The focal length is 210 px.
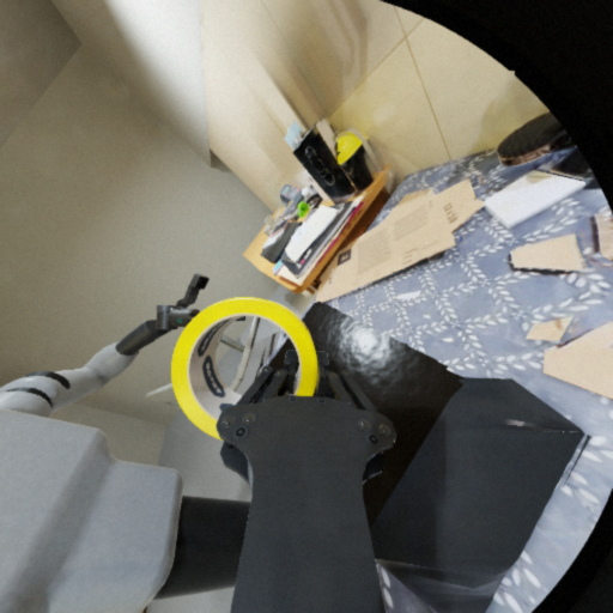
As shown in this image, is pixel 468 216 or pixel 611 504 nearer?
pixel 611 504

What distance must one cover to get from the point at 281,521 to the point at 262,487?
0.012 meters

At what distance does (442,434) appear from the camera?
7.16 inches

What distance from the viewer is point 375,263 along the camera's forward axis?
0.533 meters

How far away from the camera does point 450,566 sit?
6.81 inches

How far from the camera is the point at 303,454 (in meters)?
0.091

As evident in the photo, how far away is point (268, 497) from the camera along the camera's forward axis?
0.251ft

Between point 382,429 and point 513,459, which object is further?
point 513,459

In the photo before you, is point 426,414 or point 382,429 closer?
point 382,429

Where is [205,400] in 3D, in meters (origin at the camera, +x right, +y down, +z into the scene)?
(-0.077, 0.071, 0.155)

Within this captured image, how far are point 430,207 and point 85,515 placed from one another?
841mm

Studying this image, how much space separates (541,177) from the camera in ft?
1.144

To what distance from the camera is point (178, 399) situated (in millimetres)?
148

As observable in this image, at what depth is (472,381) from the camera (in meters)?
0.186

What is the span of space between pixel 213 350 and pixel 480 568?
0.978ft

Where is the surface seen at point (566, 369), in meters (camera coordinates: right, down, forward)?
(0.282, 0.068, 0.222)

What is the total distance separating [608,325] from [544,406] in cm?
13.1

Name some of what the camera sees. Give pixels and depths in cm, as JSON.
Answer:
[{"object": "yellow tape roll", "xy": [196, 357], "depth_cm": 15.8}, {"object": "large flattened brown carton", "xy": [430, 213], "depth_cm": 48.5}, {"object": "round black-topped disc", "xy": [526, 150], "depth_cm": 32.5}]
